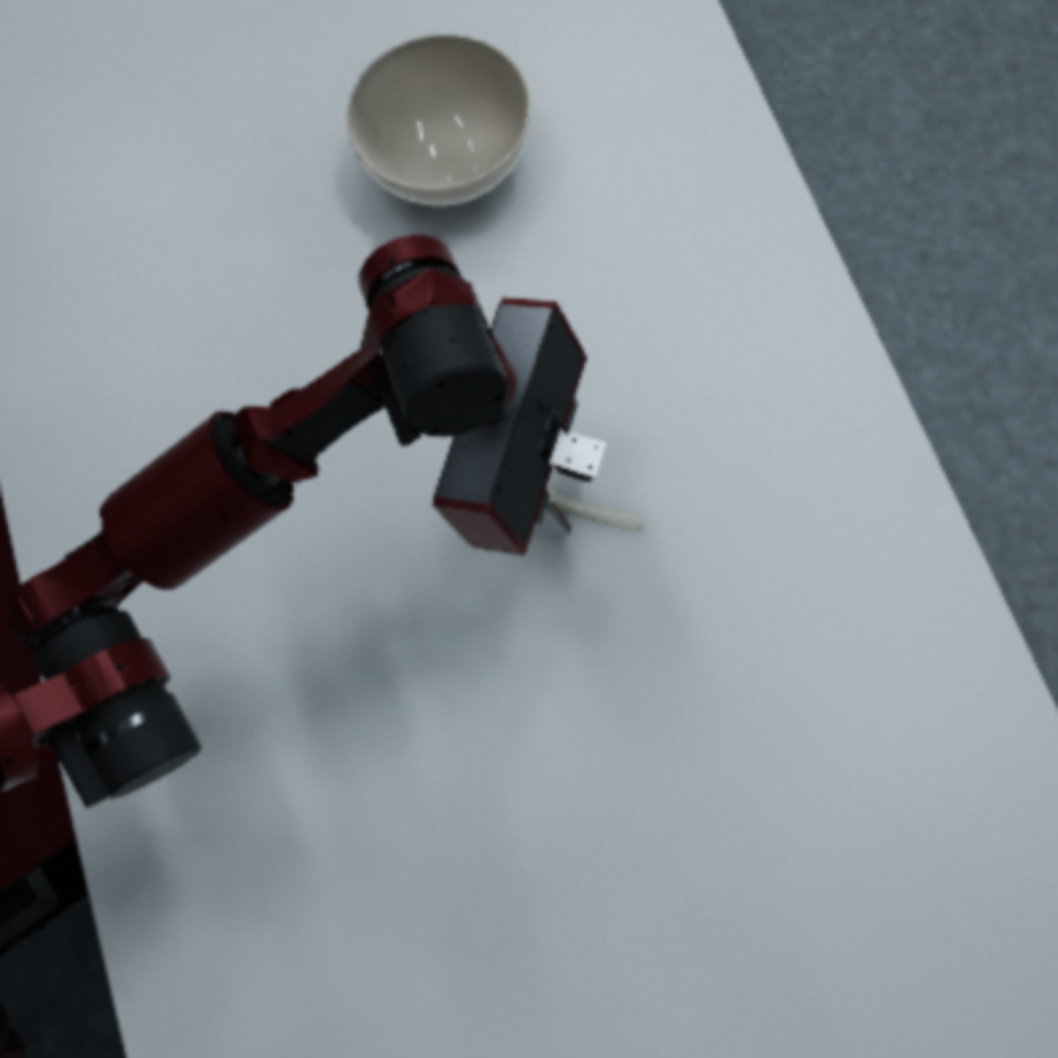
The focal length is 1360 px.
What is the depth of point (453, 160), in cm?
116.1
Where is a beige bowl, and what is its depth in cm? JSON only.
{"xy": [440, 133], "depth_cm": 116.8}
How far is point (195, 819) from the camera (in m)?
1.003
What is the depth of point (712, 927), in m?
0.952
